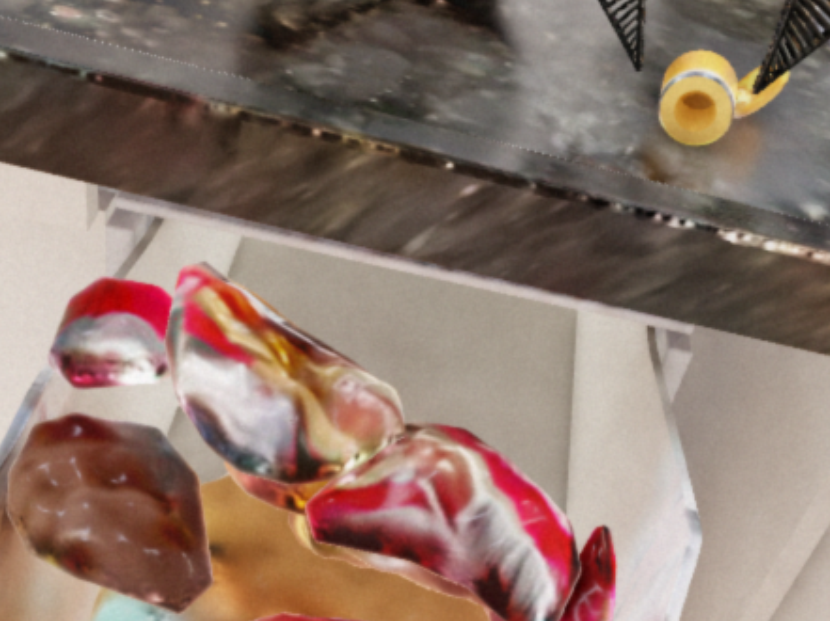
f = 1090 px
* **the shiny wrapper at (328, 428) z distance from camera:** 33.1 cm
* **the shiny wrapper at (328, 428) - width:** 7.3 cm
